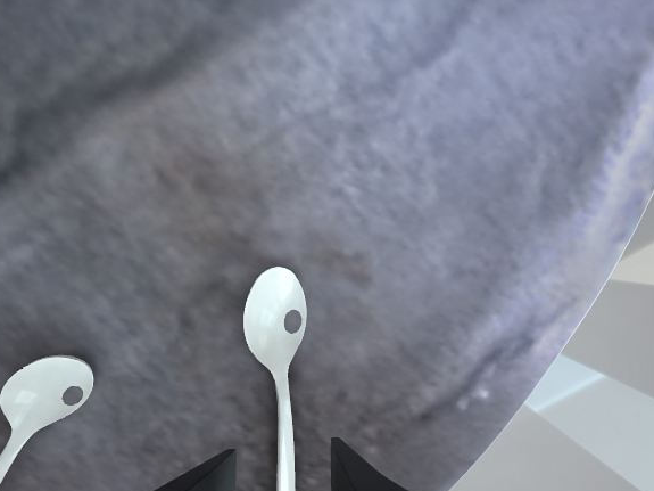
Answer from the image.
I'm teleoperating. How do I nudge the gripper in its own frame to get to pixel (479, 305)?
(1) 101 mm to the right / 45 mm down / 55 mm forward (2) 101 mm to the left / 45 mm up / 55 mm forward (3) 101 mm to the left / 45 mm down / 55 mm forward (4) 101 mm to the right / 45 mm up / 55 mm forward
(4) 101 mm to the right / 45 mm up / 55 mm forward
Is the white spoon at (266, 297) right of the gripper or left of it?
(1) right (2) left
(2) left
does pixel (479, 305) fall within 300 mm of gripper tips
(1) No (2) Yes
(2) Yes
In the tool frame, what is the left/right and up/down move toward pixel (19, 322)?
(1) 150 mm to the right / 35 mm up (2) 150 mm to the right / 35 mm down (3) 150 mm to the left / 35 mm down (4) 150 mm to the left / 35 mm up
(4) 150 mm to the left / 35 mm up
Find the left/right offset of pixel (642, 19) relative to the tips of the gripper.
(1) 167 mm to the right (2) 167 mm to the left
(1) 167 mm to the right
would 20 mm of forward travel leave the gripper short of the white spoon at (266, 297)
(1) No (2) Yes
(2) Yes
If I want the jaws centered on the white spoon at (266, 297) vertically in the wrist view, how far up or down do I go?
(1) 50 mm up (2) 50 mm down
(1) 50 mm up
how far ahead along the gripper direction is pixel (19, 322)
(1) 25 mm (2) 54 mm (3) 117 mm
(2) 54 mm
